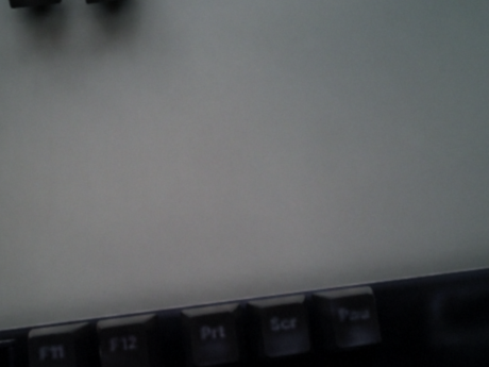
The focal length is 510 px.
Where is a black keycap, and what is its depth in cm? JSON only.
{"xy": [69, 357], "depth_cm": 13.3}
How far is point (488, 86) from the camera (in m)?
0.176
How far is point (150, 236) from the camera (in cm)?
16.8
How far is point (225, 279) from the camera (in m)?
0.166
